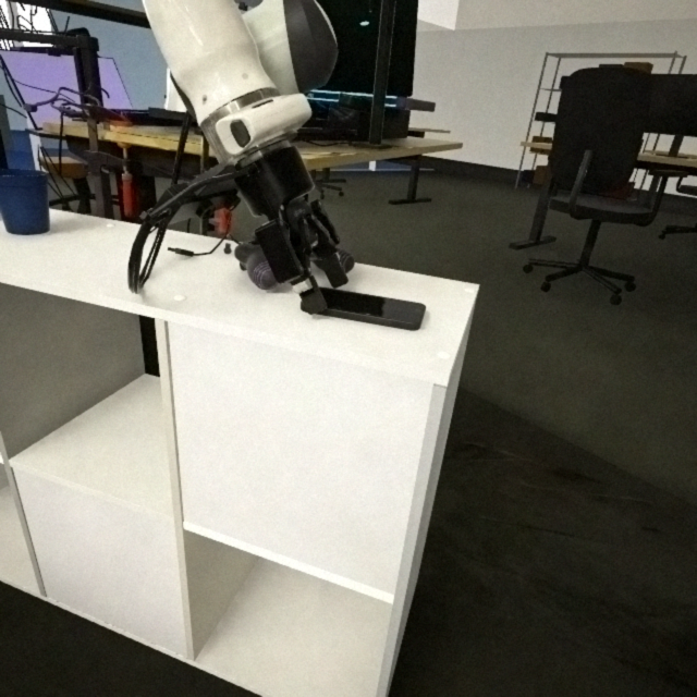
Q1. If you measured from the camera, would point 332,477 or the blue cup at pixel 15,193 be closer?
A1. point 332,477

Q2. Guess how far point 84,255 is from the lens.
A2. 0.659m

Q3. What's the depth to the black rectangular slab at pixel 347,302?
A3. 0.555m

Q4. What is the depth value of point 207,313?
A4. 0.516m

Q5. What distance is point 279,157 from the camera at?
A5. 0.486m

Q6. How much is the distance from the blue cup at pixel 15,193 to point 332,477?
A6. 0.596m

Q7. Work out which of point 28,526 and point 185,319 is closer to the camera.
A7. point 185,319

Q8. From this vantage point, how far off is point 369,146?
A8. 1.136m

